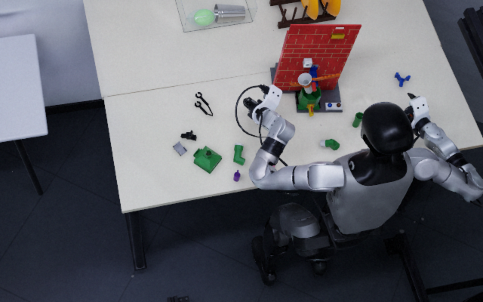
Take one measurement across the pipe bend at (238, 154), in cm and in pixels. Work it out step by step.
Actual size ≈ 6.7 cm
Edges: (238, 164), (240, 143)
Size in pixels = √((240 − 238)² + (164 − 143)²) = 21 px
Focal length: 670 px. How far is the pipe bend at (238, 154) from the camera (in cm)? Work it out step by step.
Distance = focal length × actual size ÷ size in pixels = 670 × 6.7 ÷ 21 = 213.8 cm
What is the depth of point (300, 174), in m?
1.794
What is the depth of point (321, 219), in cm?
250.9
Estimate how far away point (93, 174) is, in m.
2.868
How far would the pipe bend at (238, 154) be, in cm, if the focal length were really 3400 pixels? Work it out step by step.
Distance = focal length × actual size ÷ size in pixels = 3400 × 6.7 ÷ 21 = 1084.8 cm
